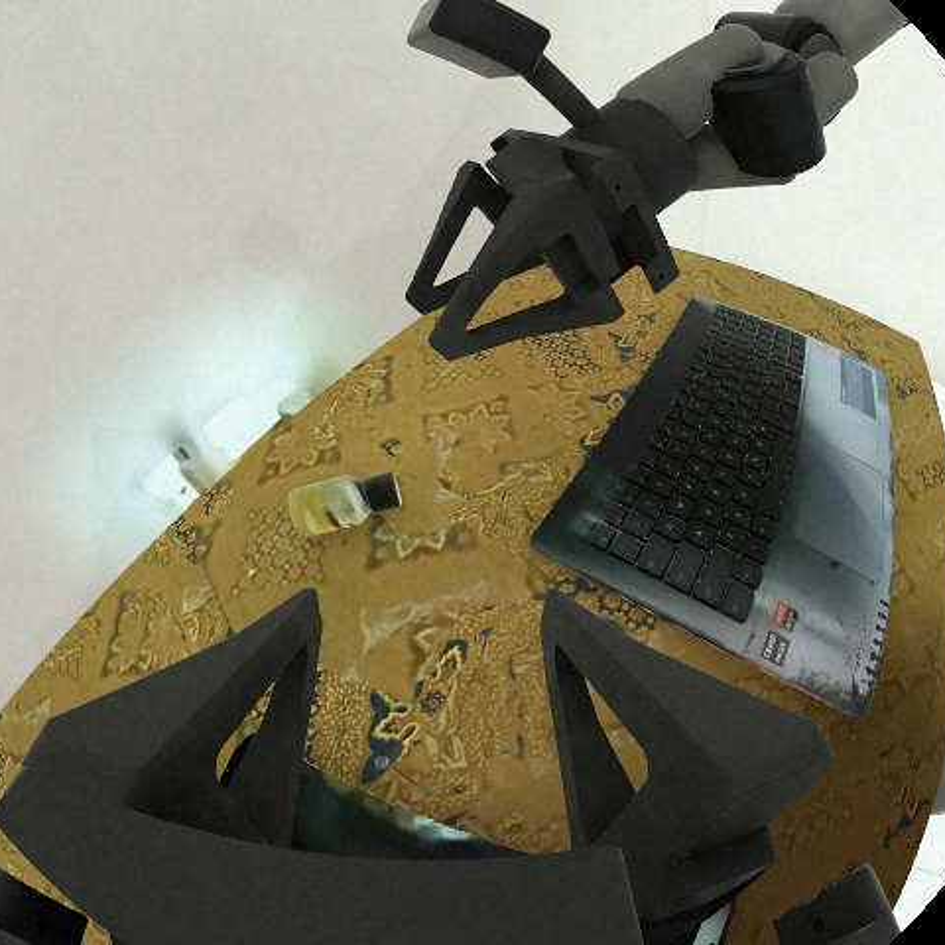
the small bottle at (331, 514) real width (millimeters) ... 30
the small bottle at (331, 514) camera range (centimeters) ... 27
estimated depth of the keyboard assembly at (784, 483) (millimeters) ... 241
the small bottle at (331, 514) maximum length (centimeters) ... 5
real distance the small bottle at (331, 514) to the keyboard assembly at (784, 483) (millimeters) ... 300
